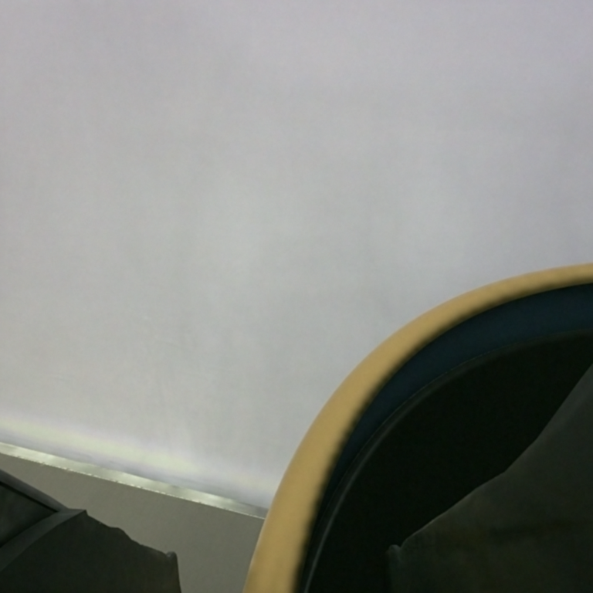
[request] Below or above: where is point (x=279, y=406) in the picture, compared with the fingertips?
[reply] Above
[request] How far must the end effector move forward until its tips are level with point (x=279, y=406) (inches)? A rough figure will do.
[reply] Around 11 in
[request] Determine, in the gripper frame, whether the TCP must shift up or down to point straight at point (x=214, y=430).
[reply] Down
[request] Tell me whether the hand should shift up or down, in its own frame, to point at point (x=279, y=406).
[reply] Down
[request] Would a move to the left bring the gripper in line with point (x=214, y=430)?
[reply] Yes
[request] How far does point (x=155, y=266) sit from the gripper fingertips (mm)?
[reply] Around 279 mm
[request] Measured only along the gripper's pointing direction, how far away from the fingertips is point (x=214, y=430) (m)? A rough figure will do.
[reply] Around 0.31 m
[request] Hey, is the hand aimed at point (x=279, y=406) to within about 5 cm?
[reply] No
